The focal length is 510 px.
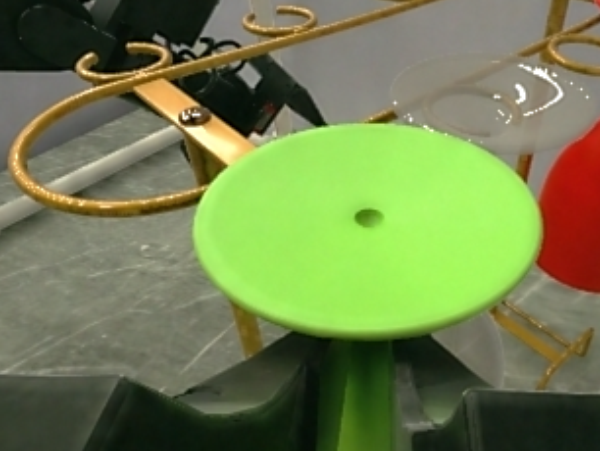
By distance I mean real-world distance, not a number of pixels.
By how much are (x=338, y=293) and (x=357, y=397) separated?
0.205ft

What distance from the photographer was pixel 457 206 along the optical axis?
11.2cm

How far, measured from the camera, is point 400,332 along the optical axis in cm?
8.3

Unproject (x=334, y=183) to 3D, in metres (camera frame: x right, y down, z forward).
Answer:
(0.010, -0.010, 0.125)

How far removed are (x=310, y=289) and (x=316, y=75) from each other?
0.645 m

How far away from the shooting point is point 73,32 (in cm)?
37.9

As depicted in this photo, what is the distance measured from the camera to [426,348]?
9.4cm

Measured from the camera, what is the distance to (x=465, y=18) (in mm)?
511

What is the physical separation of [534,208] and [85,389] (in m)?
0.097

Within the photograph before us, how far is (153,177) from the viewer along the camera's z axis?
788 millimetres

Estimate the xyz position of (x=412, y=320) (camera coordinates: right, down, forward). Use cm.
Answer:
(2.0, 1.6, 8.4)

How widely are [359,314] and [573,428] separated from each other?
0.195 feet

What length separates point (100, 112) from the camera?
97.3 cm

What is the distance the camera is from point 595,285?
0.294 metres
